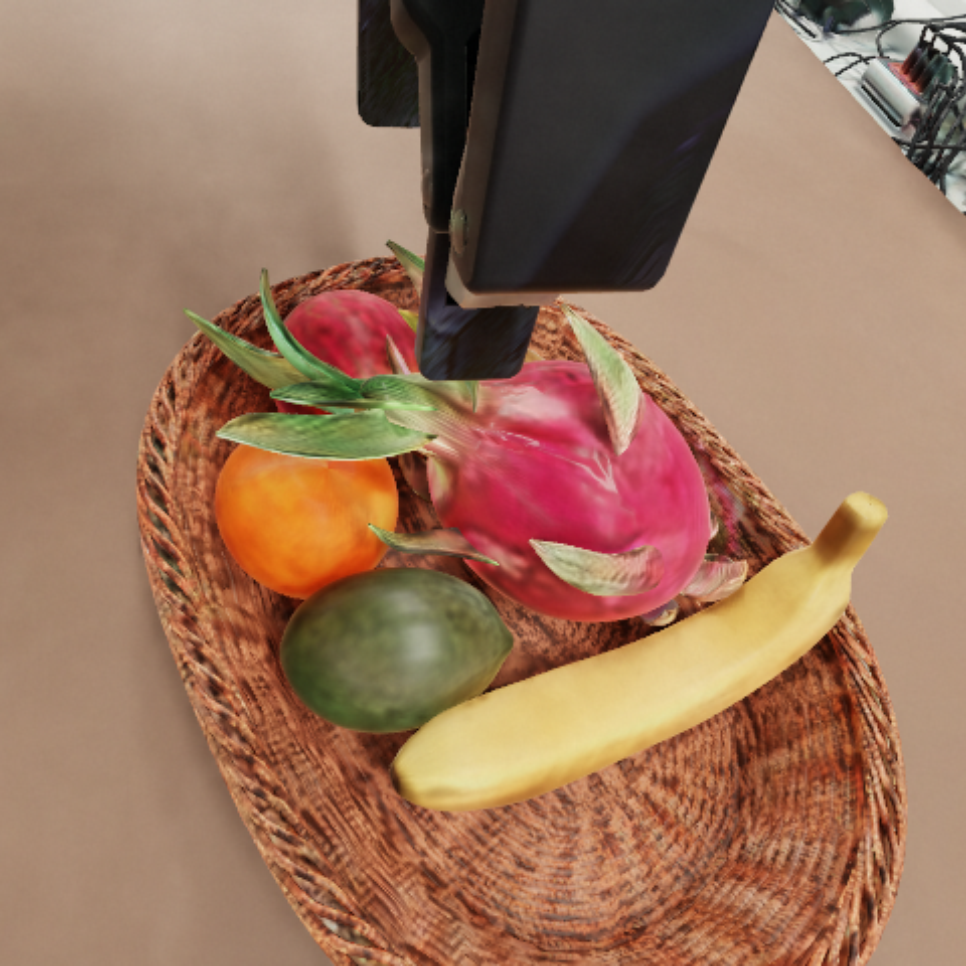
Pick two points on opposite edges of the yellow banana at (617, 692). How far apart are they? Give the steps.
True size ≈ 18.1 cm
Opposite edges: (412, 802), (855, 566)
Size in the image = √((855 - 412)² + (802 - 566)²) = 502 px
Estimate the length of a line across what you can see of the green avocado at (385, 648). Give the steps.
True size ≈ 7.3 cm
Opposite edges: (298, 696), (484, 596)
Size in the image = √((484 - 298)² + (696 - 596)²) = 211 px
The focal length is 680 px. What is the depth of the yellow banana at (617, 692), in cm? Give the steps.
Distance = focal length × true size / size in the image = 680 × 18.1 / 502 = 24.5 cm
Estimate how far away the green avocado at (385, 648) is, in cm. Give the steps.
Distance = focal length × true size / size in the image = 680 × 7.3 / 211 = 23.5 cm
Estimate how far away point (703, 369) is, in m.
0.448
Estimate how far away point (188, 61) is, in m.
0.529
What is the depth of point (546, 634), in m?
0.302
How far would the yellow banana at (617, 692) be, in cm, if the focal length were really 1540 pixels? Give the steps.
Distance = focal length × true size / size in the image = 1540 × 18.1 / 502 = 55.5 cm
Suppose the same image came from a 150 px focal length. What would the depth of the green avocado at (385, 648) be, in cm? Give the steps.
Distance = focal length × true size / size in the image = 150 × 7.3 / 211 = 5.2 cm
